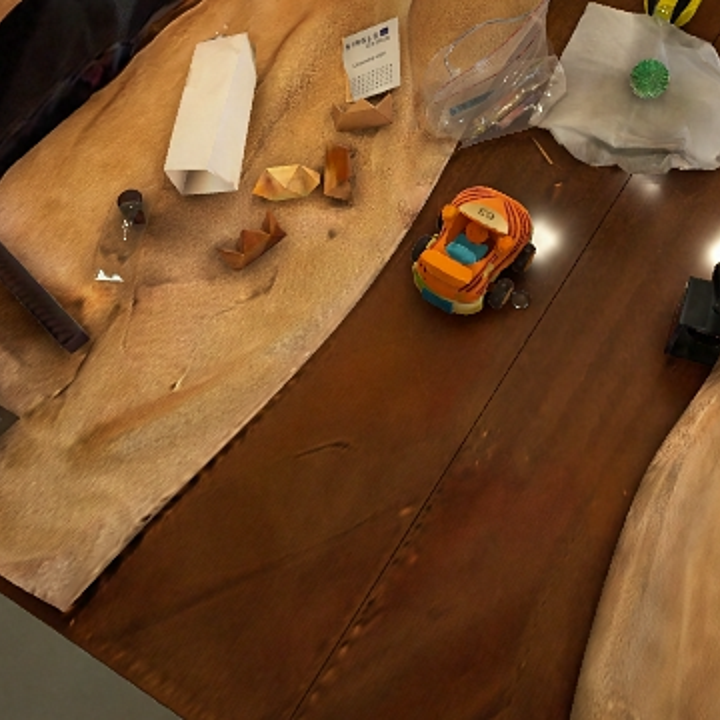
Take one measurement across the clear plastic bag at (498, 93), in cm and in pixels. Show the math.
Physical size ~ 10.7 cm
Opposite edges: (478, 24), (510, 133)
Apparent size = sqrt((510 - 478)**2 + (133 - 24)**2) = 114 px
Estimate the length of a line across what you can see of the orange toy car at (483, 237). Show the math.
Physical size ~ 11.9 cm
Opposite edges: (438, 307), (509, 198)
Apparent size = sqrt((509 - 438)**2 + (307 - 198)**2) = 130 px
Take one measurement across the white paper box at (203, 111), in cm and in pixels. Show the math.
Physical size ~ 6.5 cm
Opposite edges: (179, 108), (249, 119)
Apparent size = sqrt((249 - 179)**2 + (119 - 108)**2) = 71 px
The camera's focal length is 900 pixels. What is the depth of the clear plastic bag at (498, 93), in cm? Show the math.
Depth = focal length * physical size / apparent size = 900 * 10.7 / 114 = 84.5 cm
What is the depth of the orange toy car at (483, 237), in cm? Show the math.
Depth = focal length * physical size / apparent size = 900 * 11.9 / 130 = 82.4 cm
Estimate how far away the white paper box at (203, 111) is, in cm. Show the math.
Depth = focal length * physical size / apparent size = 900 * 6.5 / 71 = 82.4 cm
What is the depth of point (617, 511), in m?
0.768
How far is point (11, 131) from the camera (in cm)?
87.8
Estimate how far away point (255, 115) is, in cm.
90.2
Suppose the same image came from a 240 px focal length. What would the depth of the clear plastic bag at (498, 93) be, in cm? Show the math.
Depth = focal length * physical size / apparent size = 240 * 10.7 / 114 = 22.5 cm
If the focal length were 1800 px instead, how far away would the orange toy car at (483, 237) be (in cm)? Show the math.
Depth = focal length * physical size / apparent size = 1800 * 11.9 / 130 = 164.8 cm
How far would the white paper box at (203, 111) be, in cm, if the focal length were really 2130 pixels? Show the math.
Depth = focal length * physical size / apparent size = 2130 * 6.5 / 71 = 195.0 cm
